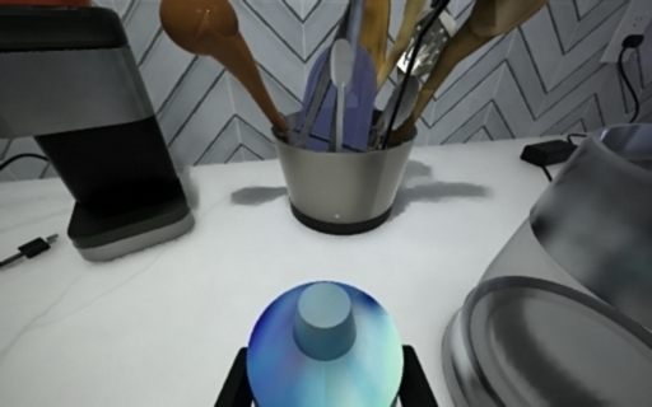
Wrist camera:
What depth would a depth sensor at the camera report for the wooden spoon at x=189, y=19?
0.234 meters
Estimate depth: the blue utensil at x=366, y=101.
0.307 meters
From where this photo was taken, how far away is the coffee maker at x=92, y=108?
0.257 meters
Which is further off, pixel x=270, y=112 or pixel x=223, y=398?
pixel x=270, y=112
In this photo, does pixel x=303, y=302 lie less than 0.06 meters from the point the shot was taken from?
no
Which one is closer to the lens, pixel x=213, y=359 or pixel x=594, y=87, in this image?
pixel x=213, y=359
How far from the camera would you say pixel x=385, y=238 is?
0.369 meters
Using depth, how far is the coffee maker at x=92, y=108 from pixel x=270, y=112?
0.183 meters
